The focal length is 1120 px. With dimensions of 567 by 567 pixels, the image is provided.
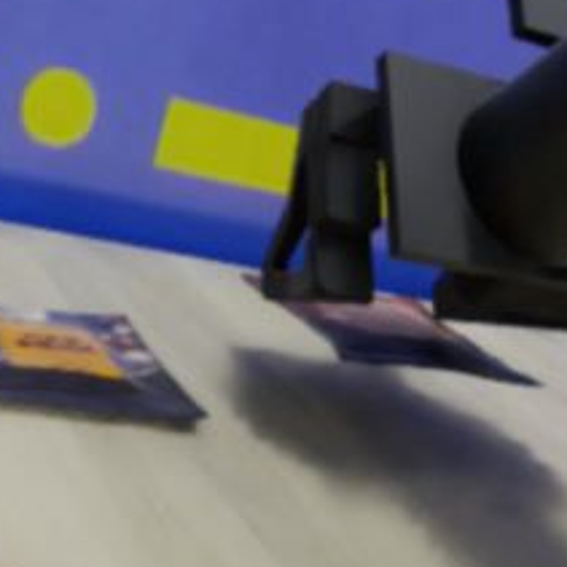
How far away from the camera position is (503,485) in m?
0.387

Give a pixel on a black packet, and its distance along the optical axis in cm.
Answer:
[393, 334], 39.4 cm

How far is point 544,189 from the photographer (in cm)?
31.8

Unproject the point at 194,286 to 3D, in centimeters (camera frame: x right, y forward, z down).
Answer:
(-4.1, 51.9, 0.2)

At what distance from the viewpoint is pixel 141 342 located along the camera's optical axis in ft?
1.318

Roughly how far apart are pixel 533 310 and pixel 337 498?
94 millimetres

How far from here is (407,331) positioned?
1.323 ft

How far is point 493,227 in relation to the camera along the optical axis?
1.105ft

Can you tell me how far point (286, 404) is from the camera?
398 millimetres

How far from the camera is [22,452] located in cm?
29.3

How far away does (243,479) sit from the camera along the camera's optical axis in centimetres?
32.2

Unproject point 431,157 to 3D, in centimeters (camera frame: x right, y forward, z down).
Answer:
(4.3, 33.8, -3.6)
